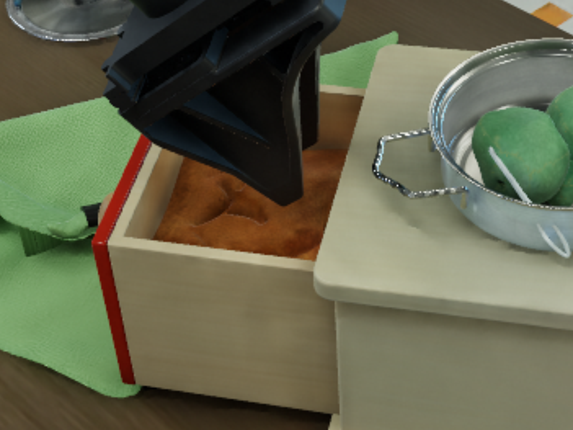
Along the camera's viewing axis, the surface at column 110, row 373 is 62.0 centimeters out.
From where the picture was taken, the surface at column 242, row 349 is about 57.4 centimeters away.
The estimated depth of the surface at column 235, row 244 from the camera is 57.0 centimeters.
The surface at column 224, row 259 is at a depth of 53.8 centimeters.
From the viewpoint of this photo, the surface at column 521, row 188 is 50.9 centimeters away.
